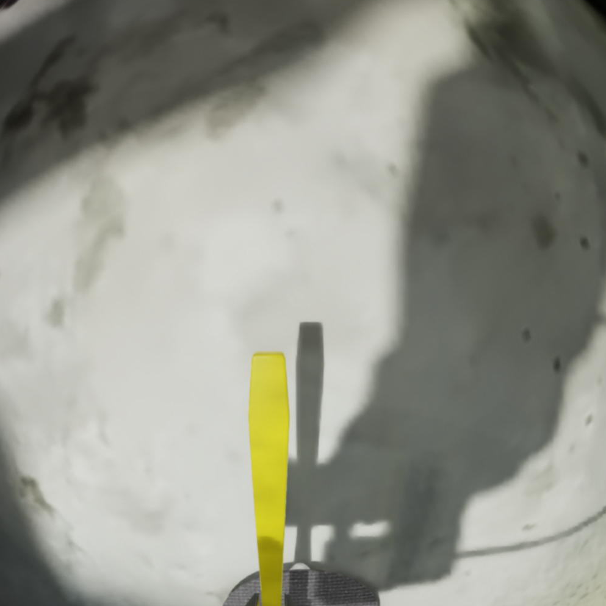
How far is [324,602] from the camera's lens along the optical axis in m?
0.186

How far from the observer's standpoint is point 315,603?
18.6 centimetres

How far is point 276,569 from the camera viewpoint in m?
0.119

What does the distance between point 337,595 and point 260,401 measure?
0.169 meters

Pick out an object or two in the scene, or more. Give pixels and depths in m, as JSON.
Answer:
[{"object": "yellow brush", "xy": [273, 384], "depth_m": 0.113}]

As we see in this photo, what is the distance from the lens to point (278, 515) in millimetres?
117

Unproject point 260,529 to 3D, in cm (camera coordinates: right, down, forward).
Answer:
(-1.4, 7.9, 11.7)

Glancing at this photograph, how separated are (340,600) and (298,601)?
0.026 meters

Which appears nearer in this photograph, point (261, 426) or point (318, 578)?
point (261, 426)

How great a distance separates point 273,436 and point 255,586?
0.145m

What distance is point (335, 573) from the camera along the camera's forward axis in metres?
0.186

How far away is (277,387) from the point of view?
0.113 m

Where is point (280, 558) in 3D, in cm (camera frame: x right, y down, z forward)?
(-0.7, 9.3, 11.9)

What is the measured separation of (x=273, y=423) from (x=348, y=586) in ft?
0.513

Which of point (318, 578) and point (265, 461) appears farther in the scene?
point (318, 578)

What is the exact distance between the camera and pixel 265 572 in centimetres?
11.9

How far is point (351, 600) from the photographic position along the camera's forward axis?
18.7 cm
